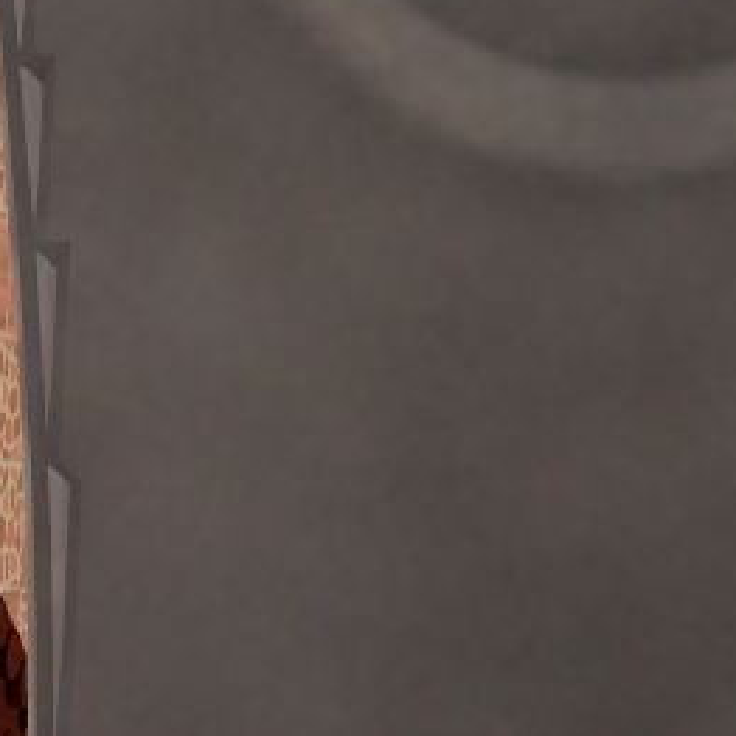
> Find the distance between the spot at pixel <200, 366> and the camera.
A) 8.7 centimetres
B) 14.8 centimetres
A)
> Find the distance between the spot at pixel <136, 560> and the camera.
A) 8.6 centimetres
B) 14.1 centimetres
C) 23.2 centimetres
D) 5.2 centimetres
A)
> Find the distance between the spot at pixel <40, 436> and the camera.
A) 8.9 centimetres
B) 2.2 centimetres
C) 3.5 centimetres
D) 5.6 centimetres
A)
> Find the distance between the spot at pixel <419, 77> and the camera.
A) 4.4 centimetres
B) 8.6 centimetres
B)
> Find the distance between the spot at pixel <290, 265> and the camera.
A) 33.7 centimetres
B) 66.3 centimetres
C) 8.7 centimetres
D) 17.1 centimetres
C)
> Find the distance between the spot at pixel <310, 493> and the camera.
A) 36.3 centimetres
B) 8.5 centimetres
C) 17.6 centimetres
B)
